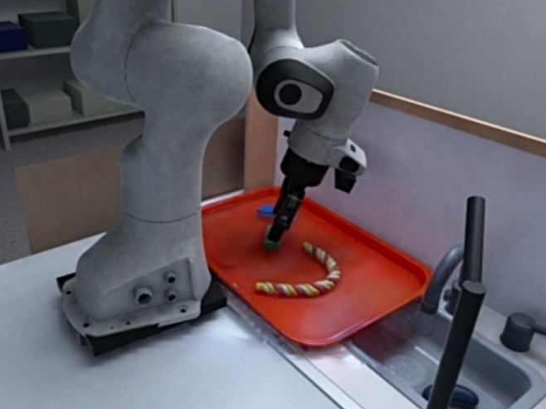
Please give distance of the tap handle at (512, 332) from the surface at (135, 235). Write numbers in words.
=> Five hundred thirty millimetres.
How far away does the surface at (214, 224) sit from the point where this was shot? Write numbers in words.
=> Nine hundred seventy-one millimetres.
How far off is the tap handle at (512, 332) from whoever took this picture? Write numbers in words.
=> Seven hundred forty-one millimetres.
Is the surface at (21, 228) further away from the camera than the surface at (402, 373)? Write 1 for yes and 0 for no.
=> 1
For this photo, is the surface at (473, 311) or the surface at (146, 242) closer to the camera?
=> The surface at (473, 311).
